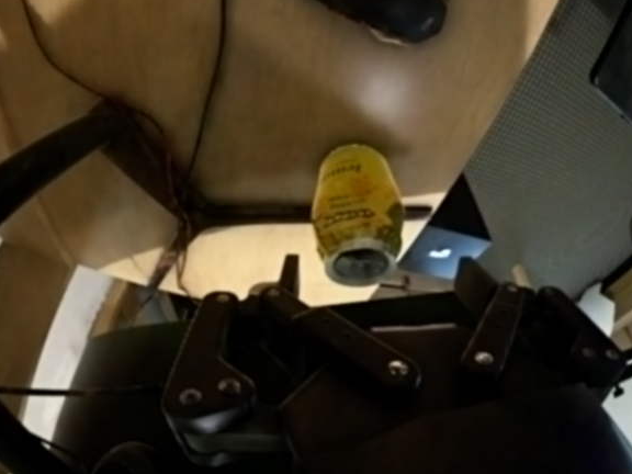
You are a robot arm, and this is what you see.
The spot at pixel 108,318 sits 1061 millimeters from the camera.
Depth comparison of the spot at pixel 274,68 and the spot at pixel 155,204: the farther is the spot at pixel 155,204.
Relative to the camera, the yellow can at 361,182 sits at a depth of 242 millimeters.
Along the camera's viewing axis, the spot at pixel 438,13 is 157 millimeters out.
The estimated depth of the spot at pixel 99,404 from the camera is 250 millimeters.
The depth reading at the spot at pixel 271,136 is 277 millimeters.
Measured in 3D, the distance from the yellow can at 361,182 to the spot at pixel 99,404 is 365 millimeters.
